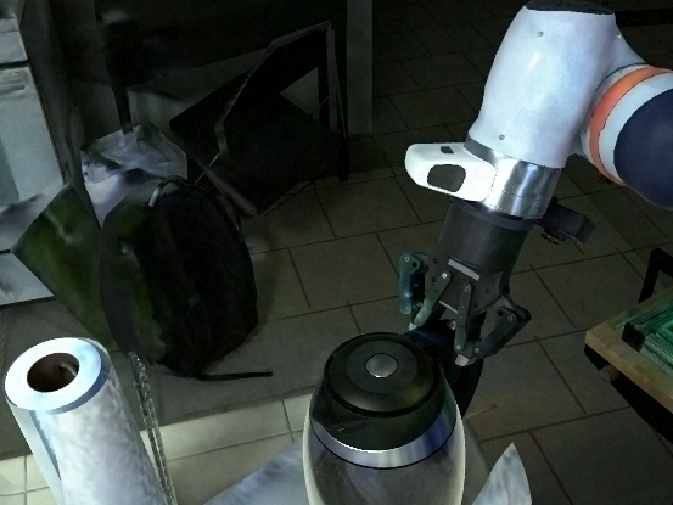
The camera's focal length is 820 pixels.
Which is at less depth: the glass kettle seen at x=370, y=454 or the black backpack? The glass kettle.
Grasp planning: width of the black backpack? Roughly is fine. 17 inches.
How far away does the white paper towel roll sit from the point where this was shot? Roughly is fine. 26 inches.
